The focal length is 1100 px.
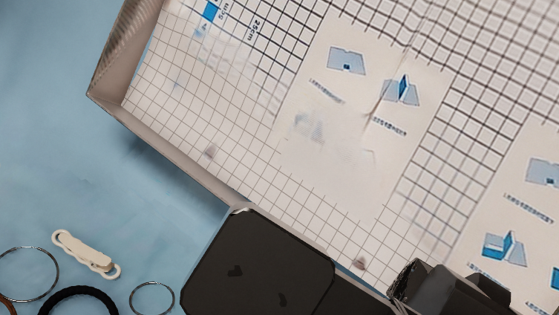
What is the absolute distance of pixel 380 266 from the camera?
0.648 m

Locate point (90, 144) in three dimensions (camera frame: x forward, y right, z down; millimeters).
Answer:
(813, -140, -10)

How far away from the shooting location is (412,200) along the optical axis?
25.33 inches

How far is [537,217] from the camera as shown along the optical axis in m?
0.603

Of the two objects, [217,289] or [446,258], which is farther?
[446,258]

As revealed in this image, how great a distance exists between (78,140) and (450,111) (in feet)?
0.997

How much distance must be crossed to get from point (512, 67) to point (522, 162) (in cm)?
5.4

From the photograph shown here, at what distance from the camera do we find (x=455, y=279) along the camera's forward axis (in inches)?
18.20

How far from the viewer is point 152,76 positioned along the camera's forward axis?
76.3 centimetres

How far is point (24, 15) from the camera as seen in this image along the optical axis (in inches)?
33.28

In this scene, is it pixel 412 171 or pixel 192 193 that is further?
pixel 192 193

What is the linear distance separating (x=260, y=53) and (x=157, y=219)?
0.489 feet

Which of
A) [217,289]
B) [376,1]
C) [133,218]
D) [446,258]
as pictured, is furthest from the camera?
[133,218]

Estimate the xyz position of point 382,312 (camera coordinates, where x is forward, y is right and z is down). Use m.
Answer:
(0.408, 0.038, 0.058)

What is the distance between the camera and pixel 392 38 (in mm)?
664

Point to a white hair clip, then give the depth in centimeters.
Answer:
(104, 261), 73.4 centimeters

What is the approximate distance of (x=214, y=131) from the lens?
730 mm

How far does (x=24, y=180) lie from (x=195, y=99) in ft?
0.473
